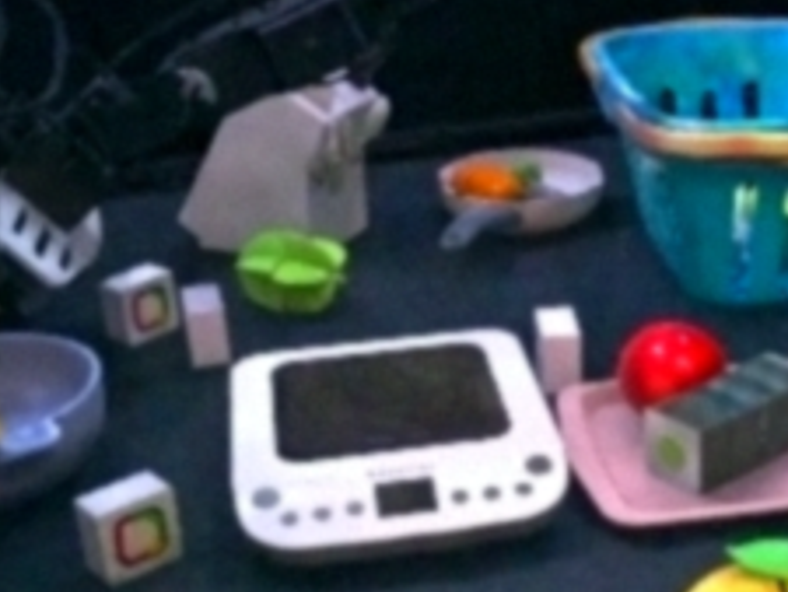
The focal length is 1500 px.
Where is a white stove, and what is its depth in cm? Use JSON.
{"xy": [386, 446], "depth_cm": 71.4}
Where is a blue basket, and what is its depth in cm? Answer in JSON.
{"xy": [702, 246], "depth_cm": 90.7}
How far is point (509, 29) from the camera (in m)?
1.22
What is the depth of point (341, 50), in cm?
79.5
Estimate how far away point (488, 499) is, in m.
0.68
